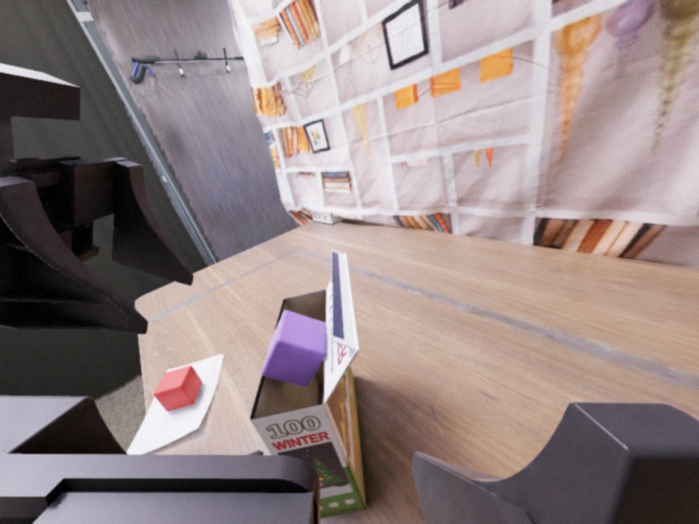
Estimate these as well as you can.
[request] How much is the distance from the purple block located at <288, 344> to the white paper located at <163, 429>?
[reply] Straight line: 32 centimetres.
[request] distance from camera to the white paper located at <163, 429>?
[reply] About 38 centimetres from the camera.
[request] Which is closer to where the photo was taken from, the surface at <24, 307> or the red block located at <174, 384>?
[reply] The surface at <24, 307> is in front.
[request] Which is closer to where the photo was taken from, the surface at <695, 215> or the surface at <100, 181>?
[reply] The surface at <100, 181> is closer to the camera.
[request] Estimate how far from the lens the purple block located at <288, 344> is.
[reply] 21 centimetres, roughly.
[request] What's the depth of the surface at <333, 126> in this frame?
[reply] Around 85 centimetres.
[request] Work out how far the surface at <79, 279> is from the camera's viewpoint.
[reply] The camera is 18 centimetres from the surface at <79, 279>.
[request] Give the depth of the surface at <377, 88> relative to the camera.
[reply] Approximately 68 centimetres.
